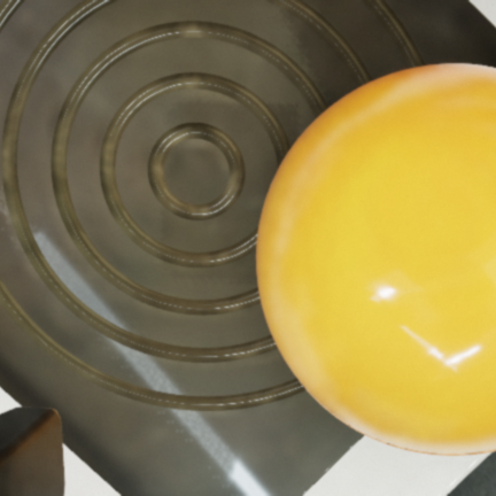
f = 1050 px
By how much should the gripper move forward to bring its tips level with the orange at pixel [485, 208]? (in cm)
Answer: 4.0
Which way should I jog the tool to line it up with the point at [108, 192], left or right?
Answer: left
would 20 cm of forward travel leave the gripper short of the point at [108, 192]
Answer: no
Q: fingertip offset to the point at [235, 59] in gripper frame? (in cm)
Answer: 3.3 left, 3.0 up, 9.5 forward
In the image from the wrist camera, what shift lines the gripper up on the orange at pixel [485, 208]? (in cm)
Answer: 0.7 right, 1.7 up
